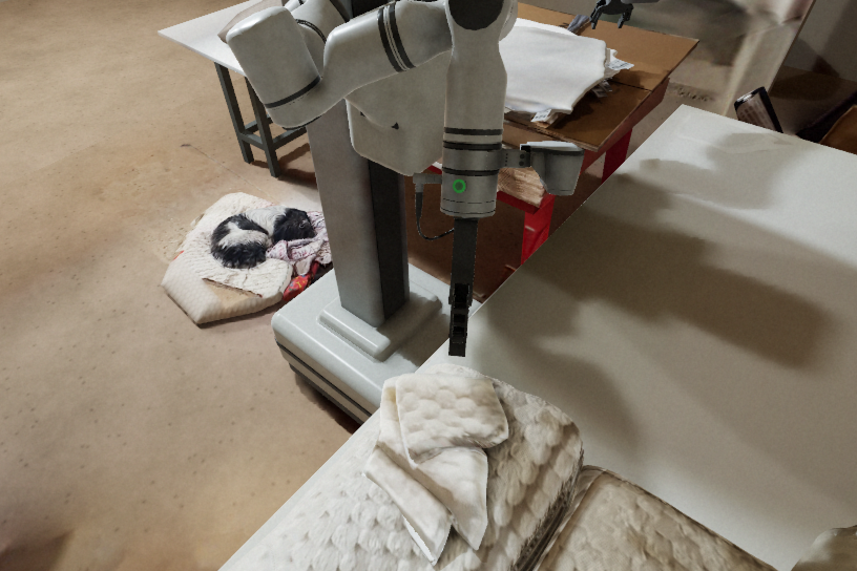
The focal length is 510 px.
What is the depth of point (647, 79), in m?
1.392
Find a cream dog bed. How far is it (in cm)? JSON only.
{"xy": [189, 276], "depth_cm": 206.4}
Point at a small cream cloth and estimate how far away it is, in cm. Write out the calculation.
Pixel: (417, 458)
Endpoints: (414, 542), (453, 375)
Span in the image = √((453 - 414)² + (542 - 375)²) = 171 px
Real span ≈ 18.5 cm
Distance from the camera = focal length × real span / span in the image = 510 × 18.5 / 171 = 55.2 cm
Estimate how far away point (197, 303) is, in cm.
199.3
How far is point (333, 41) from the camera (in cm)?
47.8
